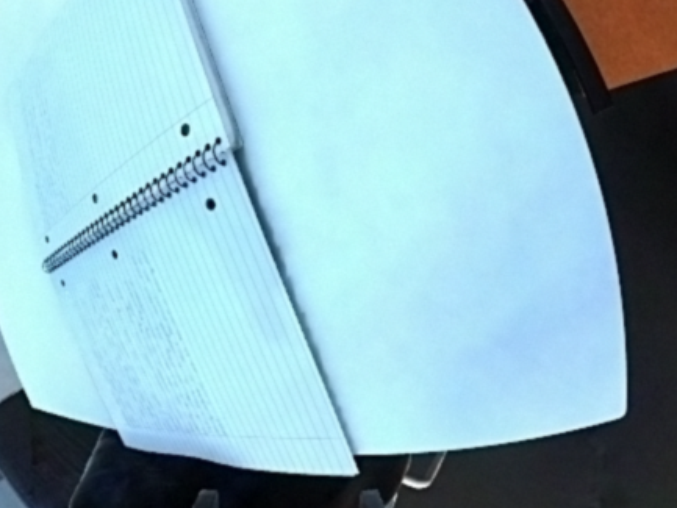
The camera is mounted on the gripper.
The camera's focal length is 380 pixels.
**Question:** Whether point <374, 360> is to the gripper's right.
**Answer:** yes

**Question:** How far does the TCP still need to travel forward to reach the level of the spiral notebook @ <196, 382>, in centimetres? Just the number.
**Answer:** 11.3

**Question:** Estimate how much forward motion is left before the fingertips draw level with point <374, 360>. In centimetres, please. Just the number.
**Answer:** 4.2

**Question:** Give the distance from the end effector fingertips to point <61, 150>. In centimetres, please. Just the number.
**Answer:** 30.0

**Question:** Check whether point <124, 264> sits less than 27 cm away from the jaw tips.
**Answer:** yes

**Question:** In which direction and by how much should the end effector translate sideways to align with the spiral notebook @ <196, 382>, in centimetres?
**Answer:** left by 6.3

